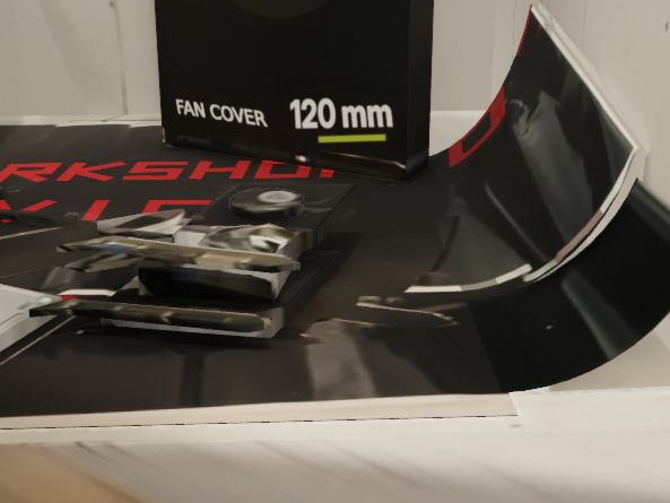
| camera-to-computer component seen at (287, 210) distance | 66.9 cm |
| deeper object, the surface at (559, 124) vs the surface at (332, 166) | The surface at (332, 166) |
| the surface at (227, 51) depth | 89.9 cm |
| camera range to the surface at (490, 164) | 83.1 cm |
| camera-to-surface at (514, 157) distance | 80.2 cm |
